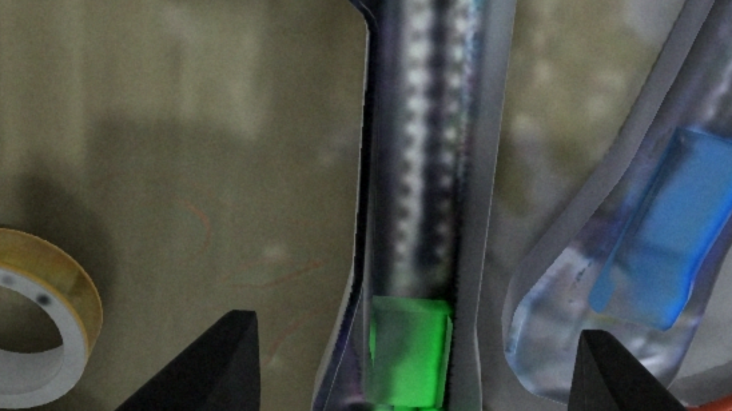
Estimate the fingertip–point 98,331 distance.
4.1 inches

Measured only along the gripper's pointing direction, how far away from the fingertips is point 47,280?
2.3 inches

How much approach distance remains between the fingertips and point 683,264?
2.1 inches

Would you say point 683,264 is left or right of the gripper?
right

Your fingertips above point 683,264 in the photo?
no

